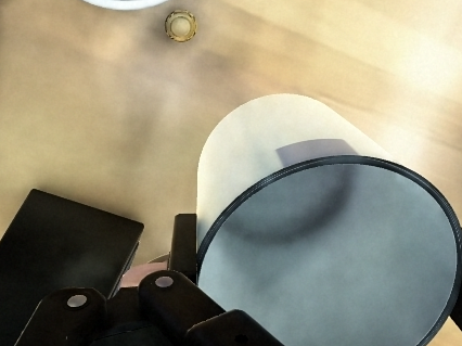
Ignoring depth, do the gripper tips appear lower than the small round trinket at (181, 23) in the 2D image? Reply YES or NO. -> YES.
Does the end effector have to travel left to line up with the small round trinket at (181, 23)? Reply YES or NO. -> YES
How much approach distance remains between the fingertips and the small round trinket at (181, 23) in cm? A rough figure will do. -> Around 10 cm forward.
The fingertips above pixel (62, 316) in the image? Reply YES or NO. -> YES.
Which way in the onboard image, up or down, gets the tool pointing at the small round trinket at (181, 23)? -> Move the hand up.
